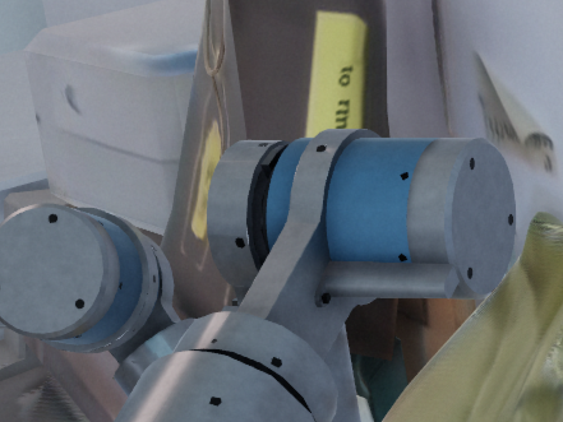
how far apart the surface at (244, 370) and the surface at (125, 51)
Give it in feet.

Approximately 4.4 feet.

Given the surface at (244, 370) and the surface at (44, 356), return the one closer to the camera.

The surface at (244, 370).

So how far away from us is the surface at (273, 250) in this picture? Give it in feet.

Approximately 3.4 feet.

